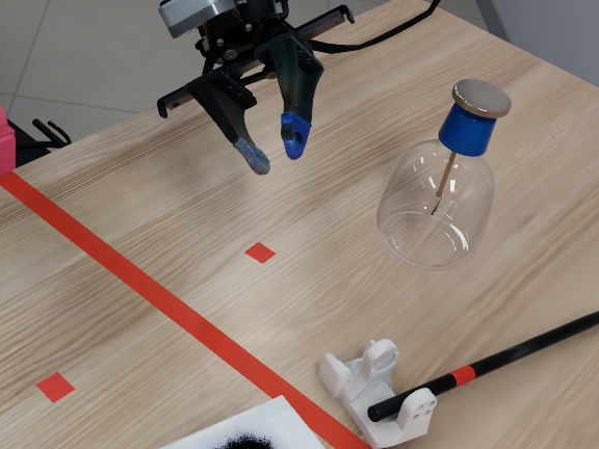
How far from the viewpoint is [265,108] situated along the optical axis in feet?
3.08

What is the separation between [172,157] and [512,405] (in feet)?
1.22

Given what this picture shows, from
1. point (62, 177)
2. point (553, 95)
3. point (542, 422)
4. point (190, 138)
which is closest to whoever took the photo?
point (542, 422)

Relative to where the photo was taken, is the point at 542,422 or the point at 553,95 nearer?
the point at 542,422

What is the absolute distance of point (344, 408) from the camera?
2.154 feet

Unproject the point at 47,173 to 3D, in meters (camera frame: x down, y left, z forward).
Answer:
(-0.045, 0.219, 0.789)

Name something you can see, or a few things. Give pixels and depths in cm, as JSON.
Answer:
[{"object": "white rod holder", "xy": [355, 395], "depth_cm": 64.5}, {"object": "clear glass container", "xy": [431, 231], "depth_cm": 75.3}, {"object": "black rod", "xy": [456, 377], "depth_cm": 65.8}]

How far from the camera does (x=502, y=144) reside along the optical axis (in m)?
0.98

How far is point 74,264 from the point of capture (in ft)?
2.33

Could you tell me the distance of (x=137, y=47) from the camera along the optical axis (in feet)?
7.83

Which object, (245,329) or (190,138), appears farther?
(190,138)

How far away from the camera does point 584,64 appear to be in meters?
2.21

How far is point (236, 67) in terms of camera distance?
2.270 feet

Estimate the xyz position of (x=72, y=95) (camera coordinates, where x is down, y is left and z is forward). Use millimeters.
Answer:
(-307, 539, 2159)

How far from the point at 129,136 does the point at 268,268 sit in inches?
8.07

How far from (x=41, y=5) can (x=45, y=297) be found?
1.96 m

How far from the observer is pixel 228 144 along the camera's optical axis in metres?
0.88

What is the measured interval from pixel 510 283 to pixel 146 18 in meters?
1.92
